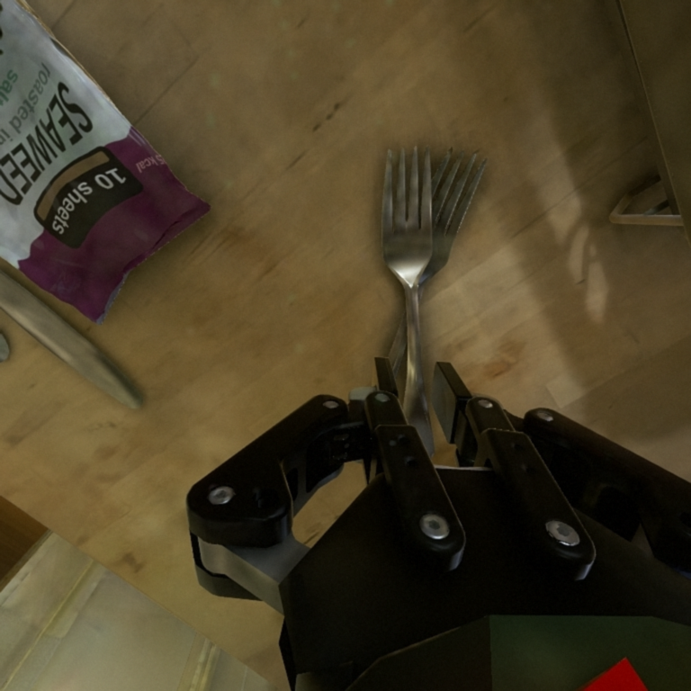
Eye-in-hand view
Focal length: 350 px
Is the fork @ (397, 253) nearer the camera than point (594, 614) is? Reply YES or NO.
NO
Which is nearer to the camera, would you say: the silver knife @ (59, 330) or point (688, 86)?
Point (688, 86)
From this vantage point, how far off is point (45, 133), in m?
0.136 metres
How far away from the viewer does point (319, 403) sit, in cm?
11.8 centimetres
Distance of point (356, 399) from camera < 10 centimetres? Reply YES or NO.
NO
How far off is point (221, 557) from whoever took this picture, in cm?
7.9 centimetres
